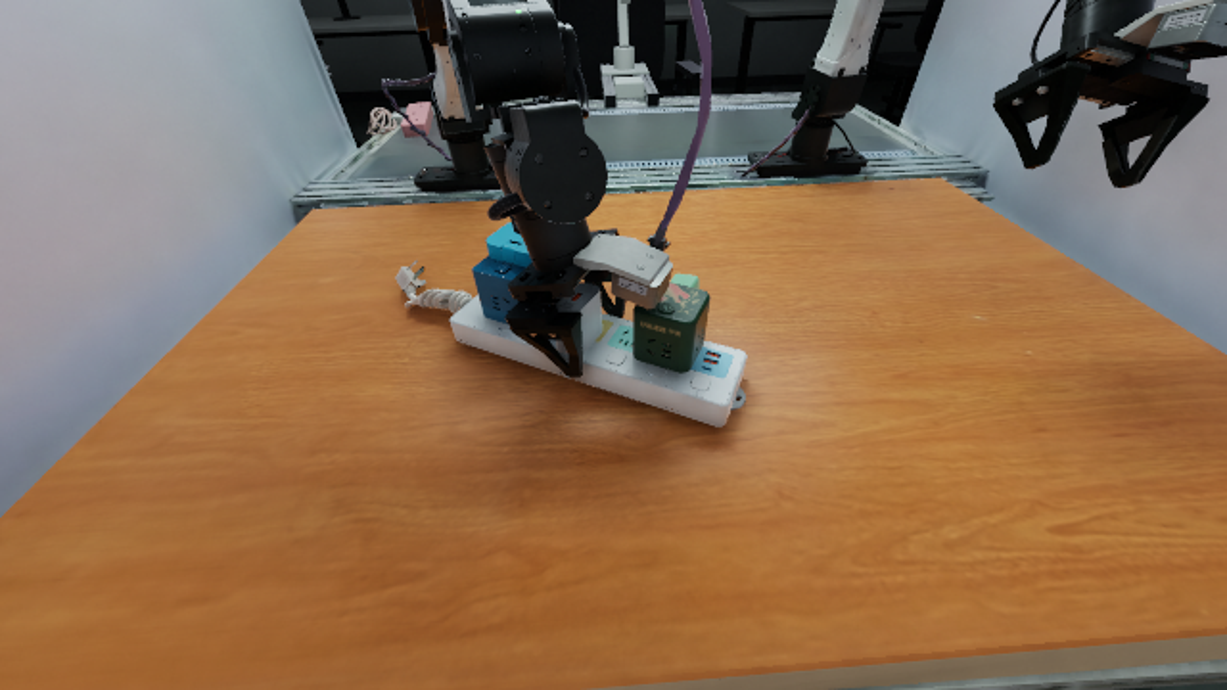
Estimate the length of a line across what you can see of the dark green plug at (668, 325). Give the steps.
Physical size ≈ 7.7 cm
Endpoints: (659, 366), (678, 284)
Apparent size = √((678 - 659)² + (366 - 284)²) = 84 px
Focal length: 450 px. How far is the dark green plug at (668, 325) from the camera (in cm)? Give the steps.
Distance = focal length × physical size / apparent size = 450 × 7.7 / 84 = 41.2 cm
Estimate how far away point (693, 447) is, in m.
0.385
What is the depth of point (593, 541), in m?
0.326
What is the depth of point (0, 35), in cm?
41.8
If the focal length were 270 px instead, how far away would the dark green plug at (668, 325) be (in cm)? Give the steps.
Distance = focal length × physical size / apparent size = 270 × 7.7 / 84 = 24.8 cm
